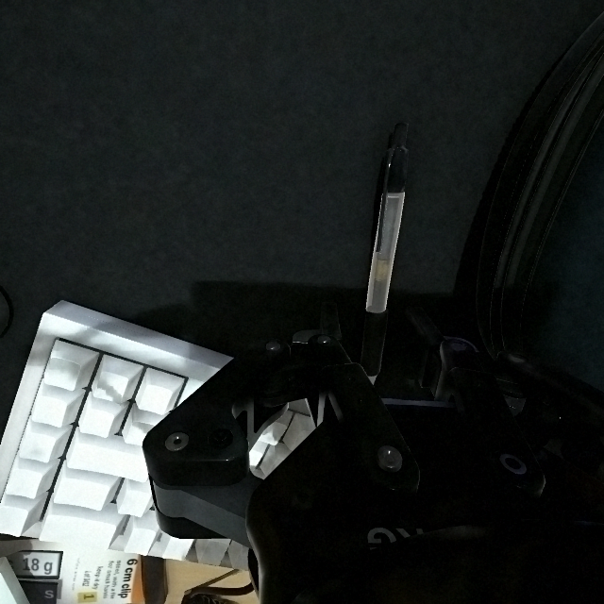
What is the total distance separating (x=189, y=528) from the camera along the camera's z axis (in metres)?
0.082

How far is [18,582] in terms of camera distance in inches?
8.33

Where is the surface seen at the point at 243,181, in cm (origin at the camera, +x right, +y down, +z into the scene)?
(-2.6, -5.3, 15.0)

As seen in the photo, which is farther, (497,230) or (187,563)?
(187,563)

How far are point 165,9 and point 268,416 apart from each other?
5.98 inches

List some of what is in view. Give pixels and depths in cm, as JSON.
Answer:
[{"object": "pen", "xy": [377, 322], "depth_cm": 17.2}]

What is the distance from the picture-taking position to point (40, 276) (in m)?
0.155

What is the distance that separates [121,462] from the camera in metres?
0.159

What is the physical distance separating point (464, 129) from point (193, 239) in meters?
0.133

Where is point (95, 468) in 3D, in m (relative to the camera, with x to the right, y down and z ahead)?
(-0.096, 0.078, 0.158)

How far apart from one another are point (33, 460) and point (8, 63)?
163mm

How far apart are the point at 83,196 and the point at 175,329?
71 mm

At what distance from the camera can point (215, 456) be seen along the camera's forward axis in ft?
0.246

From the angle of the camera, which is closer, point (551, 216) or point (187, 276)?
point (551, 216)

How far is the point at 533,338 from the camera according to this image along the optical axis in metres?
0.133

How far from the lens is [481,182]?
163 millimetres

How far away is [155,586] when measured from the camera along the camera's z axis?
0.241m
